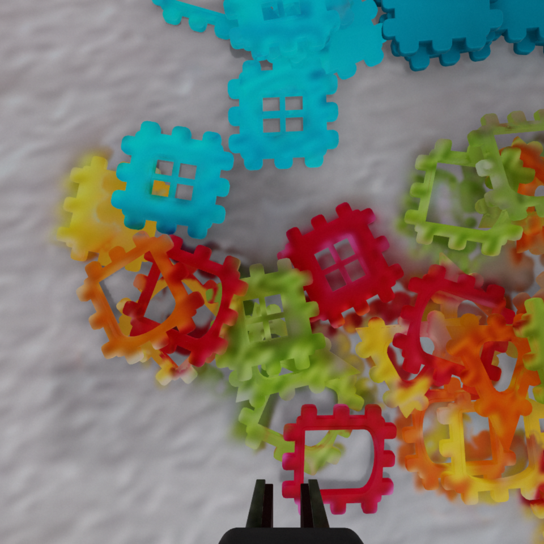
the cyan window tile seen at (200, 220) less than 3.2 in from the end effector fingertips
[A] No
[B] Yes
A
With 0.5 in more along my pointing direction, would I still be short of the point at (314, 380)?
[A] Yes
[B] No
A
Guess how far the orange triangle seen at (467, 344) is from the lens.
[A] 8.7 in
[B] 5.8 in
B
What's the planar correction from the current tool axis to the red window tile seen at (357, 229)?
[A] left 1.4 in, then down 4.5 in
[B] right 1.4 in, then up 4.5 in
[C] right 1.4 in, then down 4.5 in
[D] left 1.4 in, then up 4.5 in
B
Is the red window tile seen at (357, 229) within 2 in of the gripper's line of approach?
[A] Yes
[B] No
B
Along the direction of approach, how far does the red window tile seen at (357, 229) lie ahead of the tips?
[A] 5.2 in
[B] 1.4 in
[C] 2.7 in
B
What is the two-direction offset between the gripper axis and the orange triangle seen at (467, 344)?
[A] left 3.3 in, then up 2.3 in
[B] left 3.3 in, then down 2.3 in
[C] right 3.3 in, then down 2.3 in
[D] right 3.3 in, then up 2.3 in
D
